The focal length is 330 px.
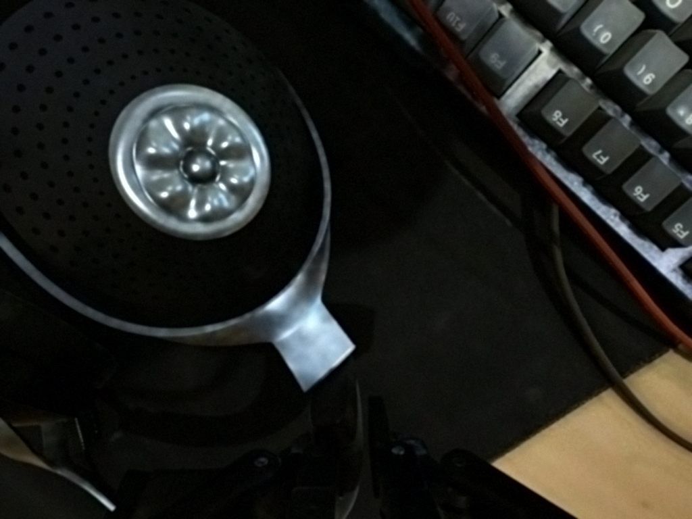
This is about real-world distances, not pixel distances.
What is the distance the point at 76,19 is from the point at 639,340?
0.248m

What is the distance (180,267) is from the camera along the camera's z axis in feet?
0.349

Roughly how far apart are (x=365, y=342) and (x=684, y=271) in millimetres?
146

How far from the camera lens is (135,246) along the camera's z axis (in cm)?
9.7

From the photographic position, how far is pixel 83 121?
84mm

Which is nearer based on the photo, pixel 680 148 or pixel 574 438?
pixel 680 148

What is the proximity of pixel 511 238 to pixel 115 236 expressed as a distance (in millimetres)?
161

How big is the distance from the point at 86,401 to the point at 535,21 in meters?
0.287

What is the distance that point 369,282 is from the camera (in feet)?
0.598

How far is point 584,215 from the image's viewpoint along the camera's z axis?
138mm

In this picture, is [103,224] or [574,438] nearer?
[103,224]

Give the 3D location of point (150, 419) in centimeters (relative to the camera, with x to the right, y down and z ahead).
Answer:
(-14.8, 12.2, 25.0)

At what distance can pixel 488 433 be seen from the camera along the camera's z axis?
0.634ft

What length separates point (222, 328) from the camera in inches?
4.20

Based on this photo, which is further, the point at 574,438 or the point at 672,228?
the point at 574,438

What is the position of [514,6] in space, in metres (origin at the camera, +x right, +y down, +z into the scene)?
(0.062, -0.093, 0.121)

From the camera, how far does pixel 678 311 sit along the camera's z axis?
153 mm
